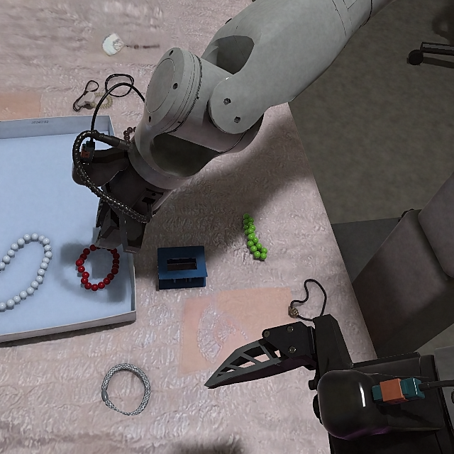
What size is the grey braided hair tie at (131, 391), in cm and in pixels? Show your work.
Physical size: about 6.0 cm
Opposite edges: (104, 377), (148, 400)
Size in the image = sqrt((148 - 104)^2 + (400 - 377)^2) = 50 px
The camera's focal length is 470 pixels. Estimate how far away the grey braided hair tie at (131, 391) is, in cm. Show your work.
Distance = focal length * physical size / size in the image = 470 * 6.0 / 50 = 56.4 cm
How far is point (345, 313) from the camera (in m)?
0.660
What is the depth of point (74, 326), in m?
0.580
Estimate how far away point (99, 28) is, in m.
0.939
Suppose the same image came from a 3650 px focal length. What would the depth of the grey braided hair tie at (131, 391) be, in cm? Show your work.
Distance = focal length * physical size / size in the image = 3650 * 6.0 / 50 = 438.0 cm
